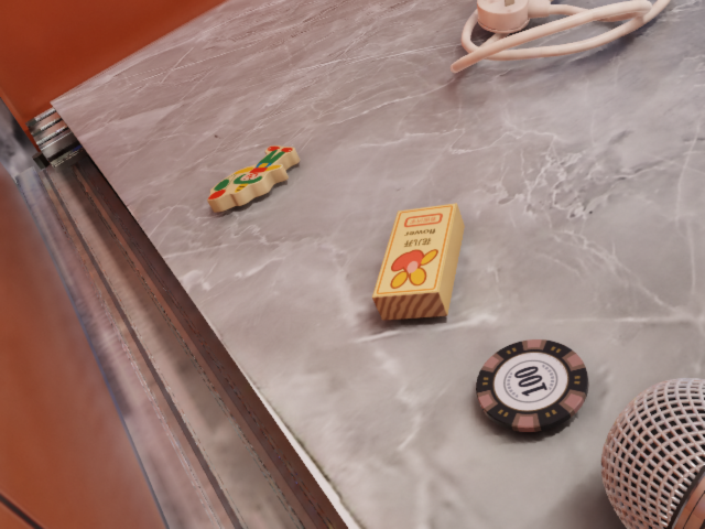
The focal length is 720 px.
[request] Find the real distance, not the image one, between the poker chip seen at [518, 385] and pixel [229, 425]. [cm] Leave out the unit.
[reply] 16.5
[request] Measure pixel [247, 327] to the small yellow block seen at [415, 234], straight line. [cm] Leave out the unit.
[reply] 9.5
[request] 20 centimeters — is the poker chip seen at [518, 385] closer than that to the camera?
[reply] no
